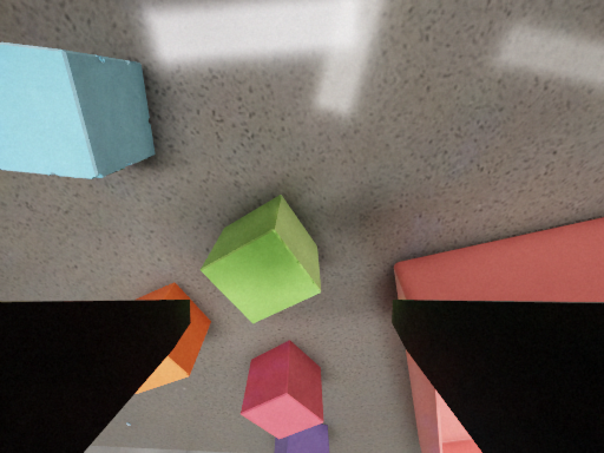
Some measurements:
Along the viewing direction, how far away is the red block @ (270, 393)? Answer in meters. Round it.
0.23 meters
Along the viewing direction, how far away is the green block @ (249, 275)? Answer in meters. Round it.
0.16 meters
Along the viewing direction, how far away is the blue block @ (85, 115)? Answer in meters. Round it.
0.12 meters
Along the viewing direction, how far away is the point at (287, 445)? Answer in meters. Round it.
0.31 meters
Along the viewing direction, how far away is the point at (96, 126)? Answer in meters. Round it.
0.13 meters
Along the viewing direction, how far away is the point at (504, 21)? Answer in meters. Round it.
0.15 meters
